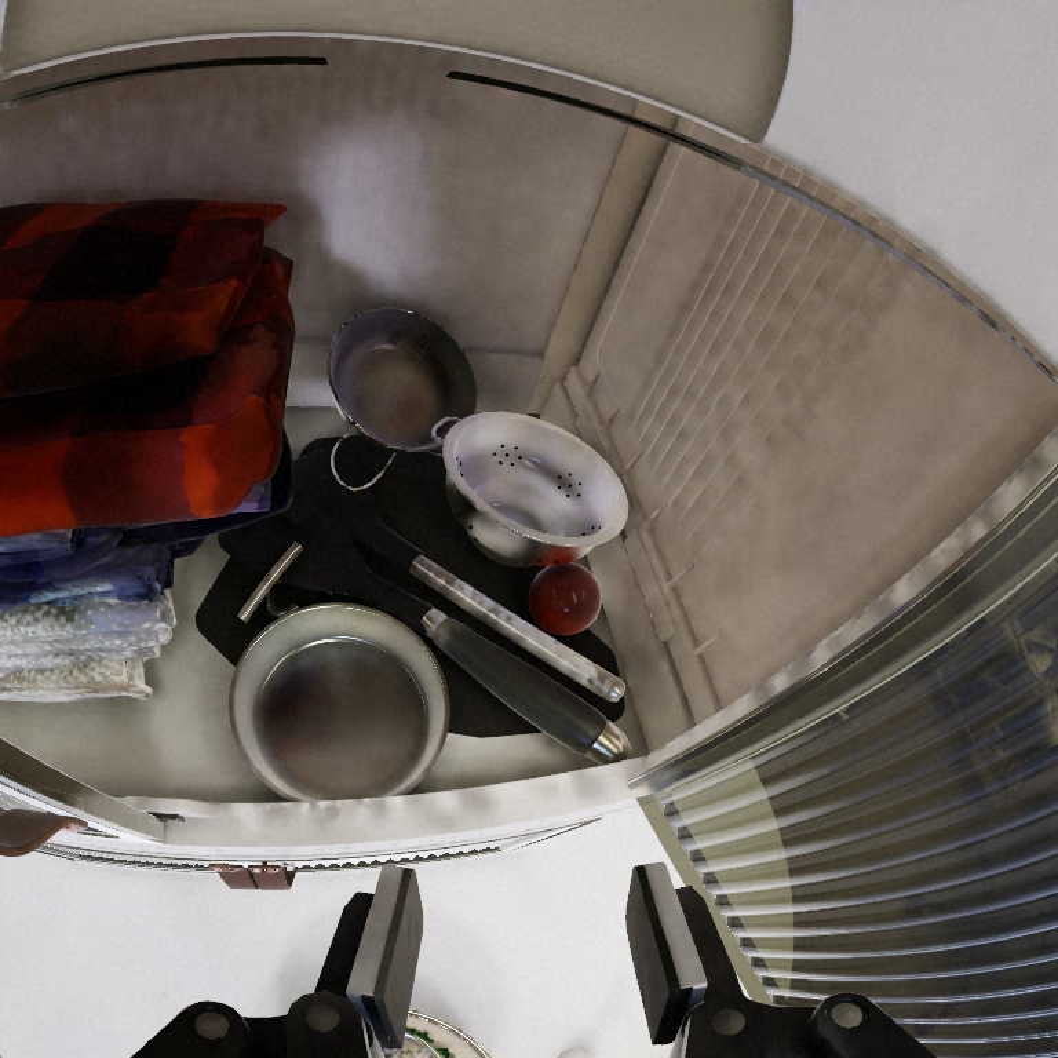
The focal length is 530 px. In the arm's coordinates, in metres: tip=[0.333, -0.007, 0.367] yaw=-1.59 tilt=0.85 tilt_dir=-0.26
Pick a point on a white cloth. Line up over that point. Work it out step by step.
White cloth: at (51, 670)
Where the gripper would land: (410, 886)
Error right in the image: about -0.179 m
Error up in the image: about 0.047 m
Image right, in the arm's axes = (cos(yaw), sin(yaw)) = (cos(-1.59), sin(-1.59)) = (-0.019, -1.000)
Image up, in the arm's axes = (-sin(yaw), cos(yaw)) = (1.000, -0.019)
Move = error right * image right + error up * image up = -0.179 * (-0.019, -1.000) + 0.047 * (1.000, -0.019) = (0.050, 0.178) m
Goal = tip + move = (0.333, -0.007) + (0.050, 0.178) = (0.383, 0.171) m
Distance to move = sqrt(0.050^2 + 0.178^2) = 0.185 m
Lined up before moving (within 0.02 m)? 0.185 >= 0.02, so no
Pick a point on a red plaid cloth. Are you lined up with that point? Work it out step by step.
Red plaid cloth: at (141, 273)
Where the gripper would land: (410, 886)
Error right in the image: about -0.151 m
Error up in the image: about 0.152 m
Image right, in the arm's axes = (cos(yaw), sin(yaw)) = (cos(-1.59), sin(-1.59)) = (-0.019, -1.000)
Image up, in the arm's axes = (-sin(yaw), cos(yaw)) = (1.000, -0.019)
Move = error right * image right + error up * image up = -0.151 * (-0.019, -1.000) + 0.152 * (1.000, -0.019) = (0.155, 0.148) m
Goal = tip + move = (0.333, -0.007) + (0.155, 0.148) = (0.488, 0.141) m
Distance to move = sqrt(0.155^2 + 0.148^2) = 0.214 m
Lined up (within 0.02 m)? 0.214 >= 0.02, so no
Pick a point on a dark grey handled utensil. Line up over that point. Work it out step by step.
Dark grey handled utensil: at (564, 712)
Where the gripper would land: (410, 886)
Error right in the image: about 0.040 m
Error up in the image: about 0.075 m
Image right, in the arm's axes = (cos(yaw), sin(yaw)) = (cos(-1.59), sin(-1.59)) = (-0.019, -1.000)
Image up, in the arm's axes = (-sin(yaw), cos(yaw)) = (1.000, -0.019)
Move = error right * image right + error up * image up = 0.040 * (-0.019, -1.000) + 0.075 * (1.000, -0.019) = (0.074, -0.041) m
Goal = tip + move = (0.333, -0.007) + (0.074, -0.041) = (0.407, -0.048) m
Distance to move = sqrt(0.074^2 + (-0.041)^2) = 0.085 m
Lined up before moving (within 0.02 m)? 0.085 >= 0.02, so no
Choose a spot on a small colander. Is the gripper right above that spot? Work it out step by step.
Small colander: at (559, 500)
Where the gripper would land: (410, 886)
Error right in the image: about 0.045 m
Error up in the image: about 0.206 m
Image right, in the arm's axes = (cos(yaw), sin(yaw)) = (cos(-1.59), sin(-1.59)) = (-0.019, -1.000)
Image up, in the arm's axes = (-sin(yaw), cos(yaw)) = (1.000, -0.019)
Move = error right * image right + error up * image up = 0.045 * (-0.019, -1.000) + 0.206 * (1.000, -0.019) = (0.205, -0.049) m
Goal = tip + move = (0.333, -0.007) + (0.205, -0.049) = (0.538, -0.056) m
Distance to move = sqrt(0.205^2 + (-0.049)^2) = 0.211 m
Lined up (within 0.02 m)? 0.211 >= 0.02, so no
